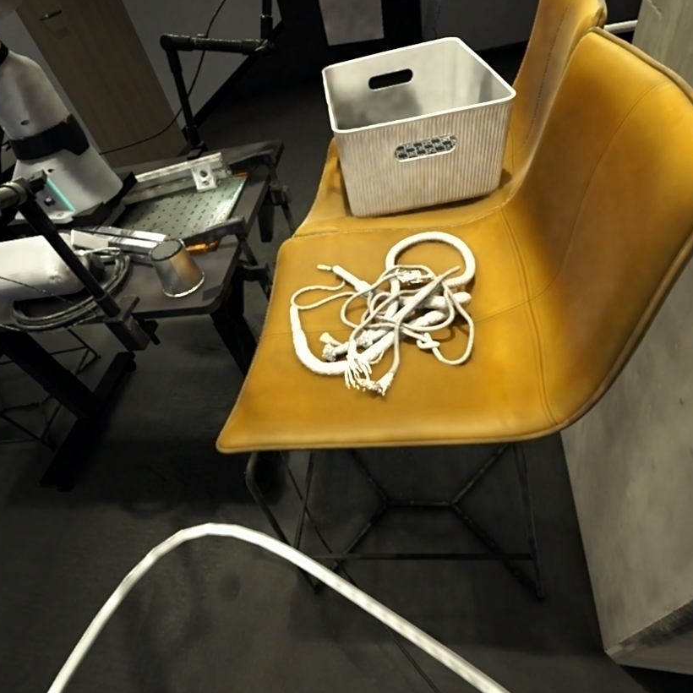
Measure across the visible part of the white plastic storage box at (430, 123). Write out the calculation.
Real size ≈ 27.9 cm
Opposite edges: (336, 142), (512, 107)
Apparent size = √((512 − 336)² + (142 − 107)²) = 179 px
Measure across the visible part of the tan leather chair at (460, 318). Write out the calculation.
Real size ≈ 112.7 cm
Opposite edges: (346, 559), (600, 28)
Apparent size = √((600 − 346)² + (559 − 28)²) = 589 px
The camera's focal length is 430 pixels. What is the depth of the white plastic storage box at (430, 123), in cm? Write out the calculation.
Distance = focal length × real size ÷ apparent size = 430 × 27.9 ÷ 179 = 67.0 cm
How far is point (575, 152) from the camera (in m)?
0.483
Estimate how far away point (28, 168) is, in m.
0.774
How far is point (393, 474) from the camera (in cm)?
124.1
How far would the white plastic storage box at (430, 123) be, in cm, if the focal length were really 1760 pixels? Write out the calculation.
Distance = focal length × real size ÷ apparent size = 1760 × 27.9 ÷ 179 = 274.3 cm
